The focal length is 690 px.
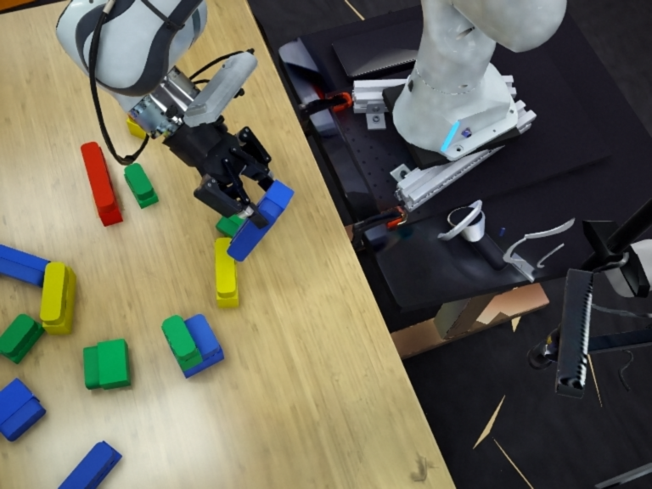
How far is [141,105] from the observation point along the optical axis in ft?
2.76

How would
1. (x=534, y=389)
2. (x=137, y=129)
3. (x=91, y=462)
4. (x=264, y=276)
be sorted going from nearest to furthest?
(x=91, y=462) → (x=264, y=276) → (x=137, y=129) → (x=534, y=389)

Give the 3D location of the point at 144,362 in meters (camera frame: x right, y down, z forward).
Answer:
(-0.269, 0.175, 1.030)

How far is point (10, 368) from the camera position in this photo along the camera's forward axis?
1.01 metres

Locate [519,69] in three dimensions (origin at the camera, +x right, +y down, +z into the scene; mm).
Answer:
(382, -346, 1367)

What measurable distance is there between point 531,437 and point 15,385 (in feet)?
4.23

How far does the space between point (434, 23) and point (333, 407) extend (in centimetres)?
57.6

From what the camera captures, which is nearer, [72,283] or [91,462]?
[91,462]

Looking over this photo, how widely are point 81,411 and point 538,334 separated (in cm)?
130.2

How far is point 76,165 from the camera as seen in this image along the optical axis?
116.9 cm

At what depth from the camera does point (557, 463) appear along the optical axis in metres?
1.75

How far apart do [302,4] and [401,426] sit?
174.6 centimetres

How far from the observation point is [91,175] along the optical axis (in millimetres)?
1095

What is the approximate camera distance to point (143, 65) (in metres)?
0.71

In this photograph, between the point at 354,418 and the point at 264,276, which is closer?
the point at 354,418

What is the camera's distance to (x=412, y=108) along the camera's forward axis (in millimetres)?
1159

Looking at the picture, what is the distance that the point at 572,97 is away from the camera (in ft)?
4.41
